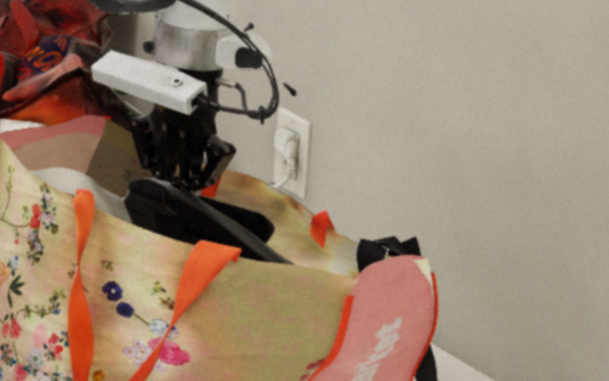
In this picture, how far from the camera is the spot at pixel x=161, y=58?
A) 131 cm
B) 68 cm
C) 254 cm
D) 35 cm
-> C) 254 cm
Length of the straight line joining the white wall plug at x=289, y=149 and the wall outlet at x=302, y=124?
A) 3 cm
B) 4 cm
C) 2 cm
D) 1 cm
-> B) 4 cm
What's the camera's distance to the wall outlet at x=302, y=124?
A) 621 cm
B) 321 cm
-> B) 321 cm
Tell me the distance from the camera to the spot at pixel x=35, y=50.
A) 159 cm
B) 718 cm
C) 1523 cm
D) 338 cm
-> D) 338 cm
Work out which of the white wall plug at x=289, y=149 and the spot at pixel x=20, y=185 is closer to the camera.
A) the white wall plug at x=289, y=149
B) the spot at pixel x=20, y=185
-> B) the spot at pixel x=20, y=185
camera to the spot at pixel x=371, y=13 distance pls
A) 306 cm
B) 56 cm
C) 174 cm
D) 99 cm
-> A) 306 cm
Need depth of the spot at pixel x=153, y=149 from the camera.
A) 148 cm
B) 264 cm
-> B) 264 cm
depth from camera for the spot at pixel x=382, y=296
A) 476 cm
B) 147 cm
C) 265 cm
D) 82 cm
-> C) 265 cm
